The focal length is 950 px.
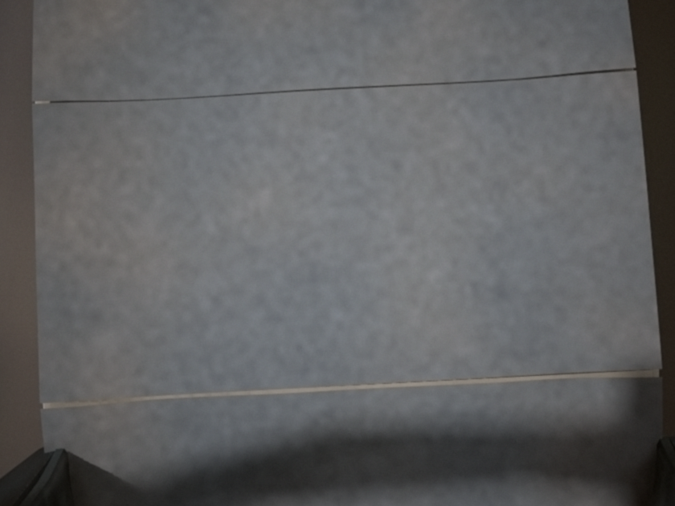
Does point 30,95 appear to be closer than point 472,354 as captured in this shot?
No

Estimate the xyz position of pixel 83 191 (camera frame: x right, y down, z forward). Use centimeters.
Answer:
(-2.6, -0.6, 9.7)

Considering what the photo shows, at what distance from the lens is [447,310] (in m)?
0.096

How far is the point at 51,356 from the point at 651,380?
60mm

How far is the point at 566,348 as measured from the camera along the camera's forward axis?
96 millimetres

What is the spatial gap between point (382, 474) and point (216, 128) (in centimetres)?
3.9

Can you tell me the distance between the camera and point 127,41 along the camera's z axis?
100 millimetres

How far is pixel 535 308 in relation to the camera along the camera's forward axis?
9.6cm

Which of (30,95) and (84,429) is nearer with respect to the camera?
(84,429)

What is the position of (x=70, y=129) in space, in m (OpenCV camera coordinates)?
(-0.027, -0.013, 0.098)

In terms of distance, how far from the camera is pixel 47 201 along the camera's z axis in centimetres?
9.7

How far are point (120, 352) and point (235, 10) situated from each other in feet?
0.123

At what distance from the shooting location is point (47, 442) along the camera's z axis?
3.77 inches

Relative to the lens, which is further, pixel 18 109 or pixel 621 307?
pixel 18 109

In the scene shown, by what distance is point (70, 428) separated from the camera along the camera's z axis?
96 millimetres

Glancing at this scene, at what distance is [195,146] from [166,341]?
20 millimetres

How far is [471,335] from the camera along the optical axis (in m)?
0.096

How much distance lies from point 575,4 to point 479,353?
0.124ft

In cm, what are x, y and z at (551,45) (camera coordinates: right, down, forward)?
(2.2, -2.2, 9.8)

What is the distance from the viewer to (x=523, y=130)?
3.85 inches
